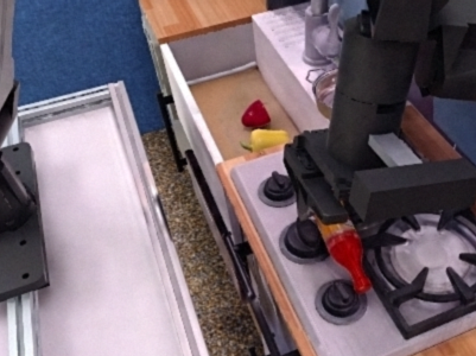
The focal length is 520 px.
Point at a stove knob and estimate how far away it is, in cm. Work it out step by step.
Position in the image: (337, 299)
Edges: (327, 287), (354, 314)
Span in the image = √((354 − 327)² + (314 − 287)²) = 38 px
Physical span ≈ 3.5 cm
Depth = focal length × physical span ÷ span in the image = 520 × 3.5 ÷ 38 = 47.9 cm
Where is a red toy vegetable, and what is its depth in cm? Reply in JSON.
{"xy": [254, 115], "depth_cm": 81.0}
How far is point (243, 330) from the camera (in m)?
1.082
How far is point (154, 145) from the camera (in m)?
1.482
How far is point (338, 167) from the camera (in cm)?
41.6
